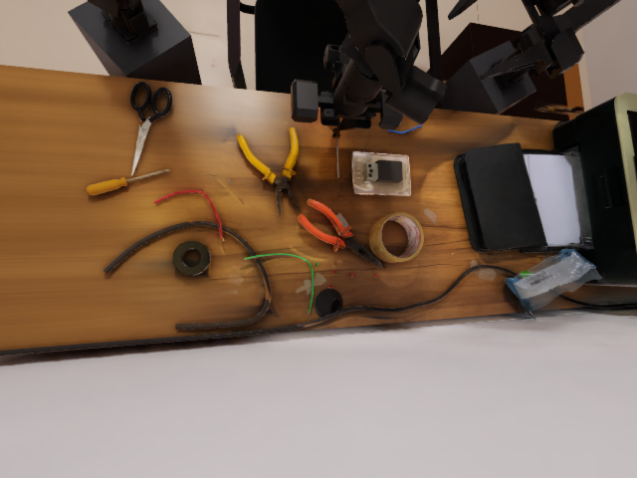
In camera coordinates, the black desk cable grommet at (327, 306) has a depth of 24.5 inches.
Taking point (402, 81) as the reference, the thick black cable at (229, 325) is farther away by 6.4 inches.
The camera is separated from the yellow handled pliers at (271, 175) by 24.1 inches.
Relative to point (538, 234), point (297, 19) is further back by 10.5 inches.
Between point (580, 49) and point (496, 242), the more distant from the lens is point (496, 242).
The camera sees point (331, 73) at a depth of 38.3 inches.
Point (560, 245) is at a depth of 29.3 inches.
